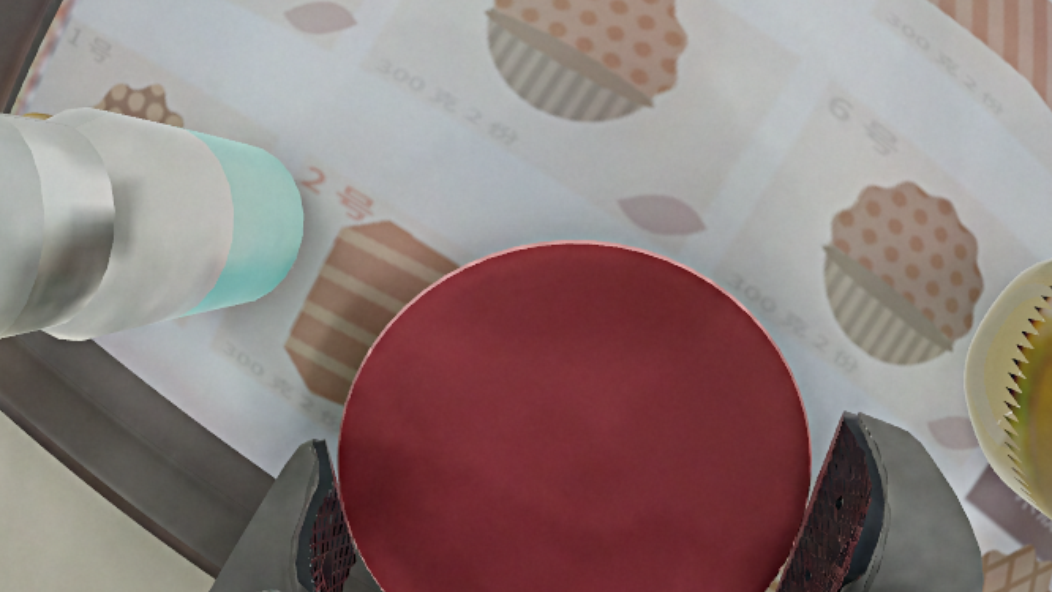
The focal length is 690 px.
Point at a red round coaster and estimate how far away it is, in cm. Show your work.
Location: (629, 425)
Endpoints: (336, 460), (811, 460)
Apparent size = 811 − 336 = 475 px
Actual size ≈ 9.1 cm
Depth = focal length × actual size ÷ apparent size = 690 × 9.1 ÷ 475 = 13.2 cm
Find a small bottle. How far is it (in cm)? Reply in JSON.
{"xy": [106, 266], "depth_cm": 8.3}
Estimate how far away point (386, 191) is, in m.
0.141
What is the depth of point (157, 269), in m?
0.091
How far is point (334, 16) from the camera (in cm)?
13.6
